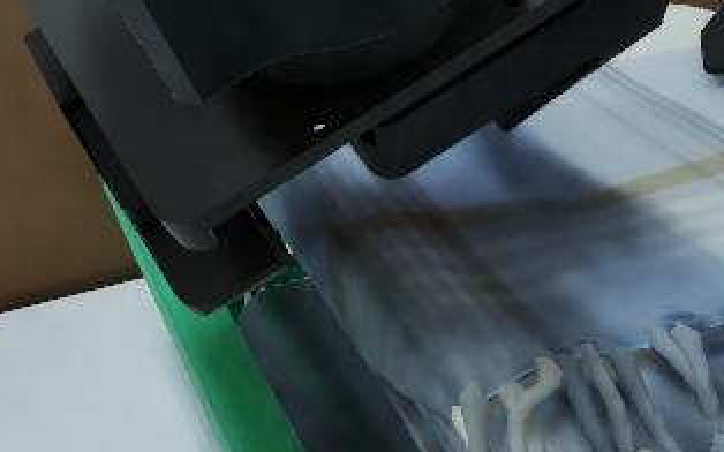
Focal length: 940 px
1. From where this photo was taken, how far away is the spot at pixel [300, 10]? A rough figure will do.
5 inches
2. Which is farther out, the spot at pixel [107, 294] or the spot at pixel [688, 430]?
the spot at pixel [107, 294]
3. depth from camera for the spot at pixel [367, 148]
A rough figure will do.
7 inches
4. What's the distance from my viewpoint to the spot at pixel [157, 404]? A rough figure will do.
15 inches
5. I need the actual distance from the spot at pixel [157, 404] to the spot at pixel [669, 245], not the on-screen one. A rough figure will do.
10 inches
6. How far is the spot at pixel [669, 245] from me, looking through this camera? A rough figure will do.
8 inches
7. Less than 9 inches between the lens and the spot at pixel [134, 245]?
no
